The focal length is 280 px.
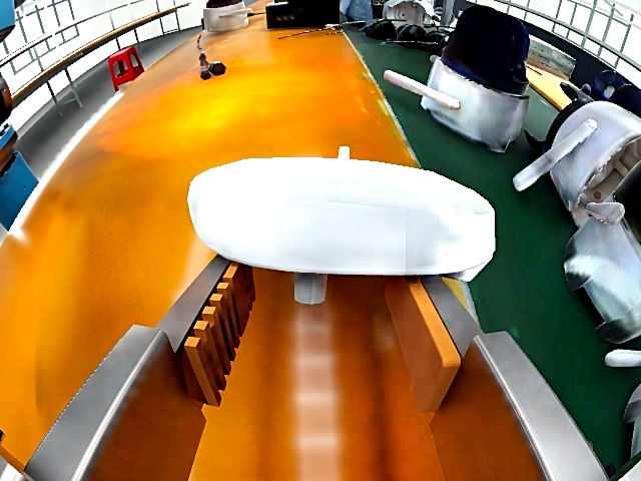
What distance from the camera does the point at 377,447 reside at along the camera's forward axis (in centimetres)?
9.4

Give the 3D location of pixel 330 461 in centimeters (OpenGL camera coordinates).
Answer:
(0.4, -9.3, -9.1)

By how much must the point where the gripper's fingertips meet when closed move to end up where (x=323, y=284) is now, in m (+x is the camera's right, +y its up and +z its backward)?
(0.001, -0.001, 0.009)

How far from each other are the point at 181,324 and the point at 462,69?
295mm

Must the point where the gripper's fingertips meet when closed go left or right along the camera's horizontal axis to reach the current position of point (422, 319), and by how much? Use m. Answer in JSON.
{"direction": "right", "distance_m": 0.018}

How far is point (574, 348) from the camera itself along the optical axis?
0.399ft

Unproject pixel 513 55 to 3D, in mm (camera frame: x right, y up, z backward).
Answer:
(221, 212, -214)

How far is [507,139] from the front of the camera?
0.232 m

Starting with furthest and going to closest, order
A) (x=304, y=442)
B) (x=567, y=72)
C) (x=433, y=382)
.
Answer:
(x=567, y=72), (x=304, y=442), (x=433, y=382)

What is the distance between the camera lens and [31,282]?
0.441 feet

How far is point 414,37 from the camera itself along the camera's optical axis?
18.50 inches

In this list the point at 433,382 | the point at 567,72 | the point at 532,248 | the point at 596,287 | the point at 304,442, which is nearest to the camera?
the point at 433,382

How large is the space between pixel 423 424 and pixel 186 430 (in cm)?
10.7

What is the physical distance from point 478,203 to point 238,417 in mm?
122

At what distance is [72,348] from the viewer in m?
0.111

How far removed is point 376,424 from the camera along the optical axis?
10.1 cm

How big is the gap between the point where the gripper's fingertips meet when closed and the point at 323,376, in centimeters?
6.7

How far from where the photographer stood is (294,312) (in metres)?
0.134

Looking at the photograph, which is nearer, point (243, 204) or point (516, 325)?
point (243, 204)

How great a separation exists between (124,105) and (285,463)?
0.461 metres

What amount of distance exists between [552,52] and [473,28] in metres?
0.782

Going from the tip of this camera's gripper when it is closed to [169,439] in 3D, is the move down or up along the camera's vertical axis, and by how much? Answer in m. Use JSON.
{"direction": "down", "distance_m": 0.020}

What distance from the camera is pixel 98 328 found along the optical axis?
12.1 centimetres

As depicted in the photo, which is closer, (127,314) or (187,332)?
(187,332)

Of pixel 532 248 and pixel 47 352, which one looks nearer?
pixel 47 352

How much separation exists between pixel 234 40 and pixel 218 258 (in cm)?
65.3

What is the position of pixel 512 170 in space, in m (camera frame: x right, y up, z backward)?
(0.193, 0.070, -0.228)
